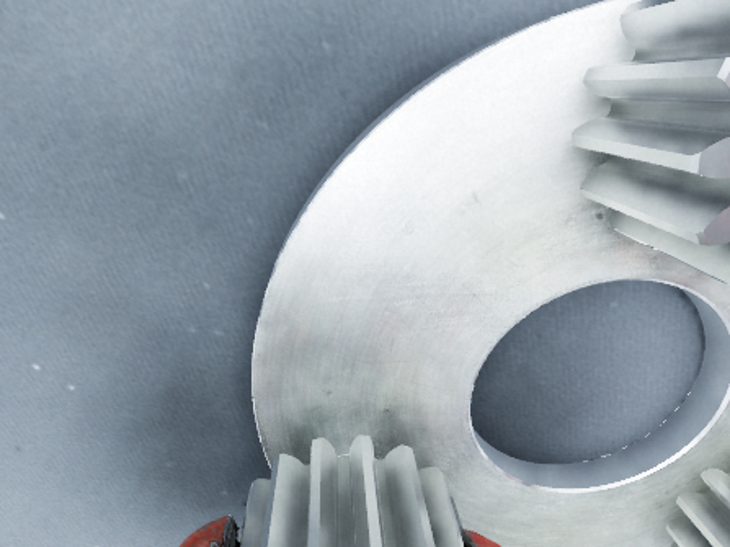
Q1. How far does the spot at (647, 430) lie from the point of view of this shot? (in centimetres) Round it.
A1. 11 cm.

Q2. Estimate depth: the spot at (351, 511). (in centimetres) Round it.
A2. Roughly 7 cm from the viewpoint.

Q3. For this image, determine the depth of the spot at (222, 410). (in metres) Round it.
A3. I'd estimate 0.10 m.

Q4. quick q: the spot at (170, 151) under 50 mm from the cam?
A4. No

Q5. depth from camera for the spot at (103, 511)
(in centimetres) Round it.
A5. Its depth is about 11 cm.

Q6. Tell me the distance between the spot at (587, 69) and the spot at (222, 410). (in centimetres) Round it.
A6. About 9 cm apart.

